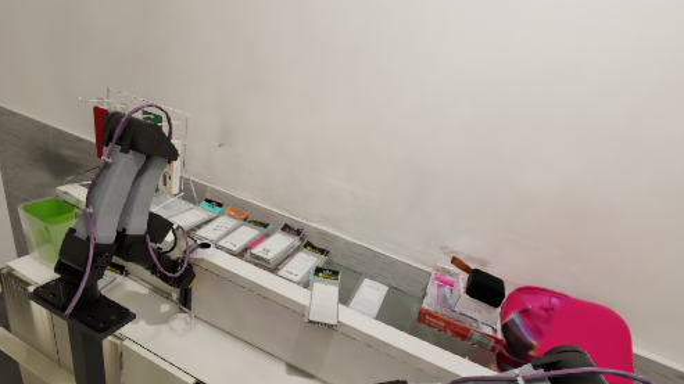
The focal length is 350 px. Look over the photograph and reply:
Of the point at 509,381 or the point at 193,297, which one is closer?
the point at 509,381

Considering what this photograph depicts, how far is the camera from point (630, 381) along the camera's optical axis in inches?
30.86

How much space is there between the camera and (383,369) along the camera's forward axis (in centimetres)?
83.2

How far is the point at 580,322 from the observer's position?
0.862 meters

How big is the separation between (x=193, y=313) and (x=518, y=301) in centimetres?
90.9

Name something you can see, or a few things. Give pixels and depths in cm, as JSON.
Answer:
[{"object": "screen protector pack", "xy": [322, 291], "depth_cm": 93.1}]

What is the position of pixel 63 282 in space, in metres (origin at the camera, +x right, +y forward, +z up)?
(-0.549, 0.664, -0.179)

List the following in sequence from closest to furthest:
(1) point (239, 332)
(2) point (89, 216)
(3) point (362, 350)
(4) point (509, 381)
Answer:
(4) point (509, 381)
(2) point (89, 216)
(3) point (362, 350)
(1) point (239, 332)

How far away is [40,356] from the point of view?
1.033 m

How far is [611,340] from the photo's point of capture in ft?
2.743

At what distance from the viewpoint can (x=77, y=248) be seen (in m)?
0.656

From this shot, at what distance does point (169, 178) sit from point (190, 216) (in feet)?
0.461

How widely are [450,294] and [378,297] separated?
0.649ft

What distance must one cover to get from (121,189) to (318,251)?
0.598 m

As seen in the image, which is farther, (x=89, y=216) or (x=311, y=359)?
(x=311, y=359)

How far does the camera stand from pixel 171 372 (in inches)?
33.25

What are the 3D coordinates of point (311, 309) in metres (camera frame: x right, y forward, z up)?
(-0.078, 0.855, -0.296)

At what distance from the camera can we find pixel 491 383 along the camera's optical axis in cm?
46.8
